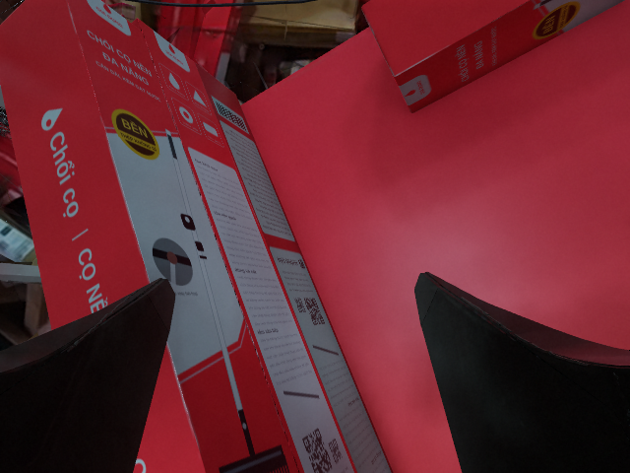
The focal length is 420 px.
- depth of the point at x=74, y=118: 27.5 cm.
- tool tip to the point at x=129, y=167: 17.1 cm.
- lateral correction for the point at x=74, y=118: Left.
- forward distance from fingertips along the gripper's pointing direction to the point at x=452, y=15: 27.5 cm.
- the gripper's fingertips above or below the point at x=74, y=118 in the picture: Below.
